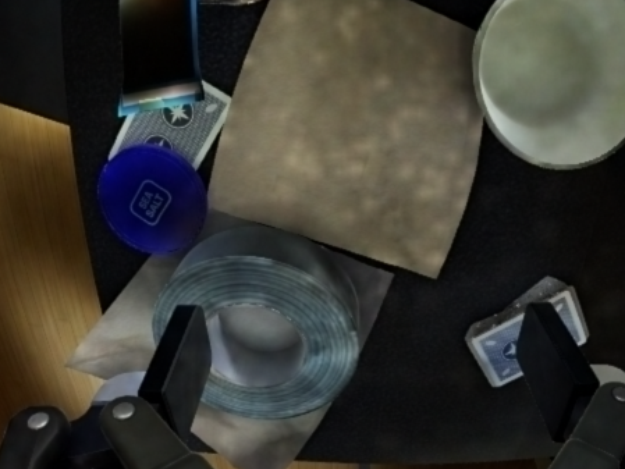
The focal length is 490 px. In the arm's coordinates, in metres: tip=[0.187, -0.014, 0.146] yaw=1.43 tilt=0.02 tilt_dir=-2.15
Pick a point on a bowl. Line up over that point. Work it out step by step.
Bowl: at (528, 75)
Going straight down, the gripper lands at: (353, 142)
Gap right in the image ≈ 0.115 m
Gap up in the image ≈ 0.051 m
Image right, in the arm's axes = (cos(yaw), sin(yaw)) = (cos(1.43), sin(1.43)) = (0.140, 0.990)
Image up, in the arm's axes = (-sin(yaw), cos(yaw)) = (-0.990, 0.140)
Move = gap right × image right + gap up × image up = 0.115 × (0.140, 0.990) + 0.051 × (-0.990, 0.140) = (-0.034, 0.121) m
New position = tip + move = (0.187, -0.014) + (-0.034, 0.121) = (0.153, 0.107) m
Length of the move = √((-0.034)² + 0.121²) = 0.126 m
Lined up before moving (within 0.02 m)? 0.126 ≥ 0.02, so no
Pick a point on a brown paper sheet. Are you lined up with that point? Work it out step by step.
Brown paper sheet: at (386, 99)
Going straight down, the gripper lands at: (353, 142)
Gap right in the image ≈ 0.021 m
Gap up in the image ≈ 0.029 m
Image right, in the arm's axes = (cos(yaw), sin(yaw)) = (cos(1.43), sin(1.43)) = (0.140, 0.990)
Image up, in the arm's axes = (-sin(yaw), cos(yaw)) = (-0.990, 0.140)
Move = gap right × image right + gap up × image up = 0.021 × (0.140, 0.990) + 0.029 × (-0.990, 0.140) = (-0.026, 0.025) m
New position = tip + move = (0.187, -0.014) + (-0.026, 0.025) = (0.161, 0.011) m
Length of the move = √((-0.026)² + 0.025²) = 0.036 m
Lined up (within 0.02 m)? 0.036 ≥ 0.02, so no
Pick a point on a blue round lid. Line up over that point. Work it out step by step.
Blue round lid: at (173, 209)
Going straight down, the gripper lands at: (353, 142)
Gap right in the image ≈ -0.128 m
Gap up in the image ≈ -0.047 m
Image right, in the arm's axes = (cos(yaw), sin(yaw)) = (cos(1.43), sin(1.43)) = (0.140, 0.990)
Image up, in the arm's axes = (-sin(yaw), cos(yaw)) = (-0.990, 0.140)
Move = gap right × image right + gap up × image up = -0.128 × (0.140, 0.990) + (-0.047) × (-0.990, 0.140) = (0.029, -0.133) m
New position = tip + move = (0.187, -0.014) + (0.029, -0.133) = (0.216, -0.147) m
Length of the move = √(0.029² + (-0.133)²) = 0.136 m
Lined up before moving (within 0.02 m)? 0.136 ≥ 0.02, so no
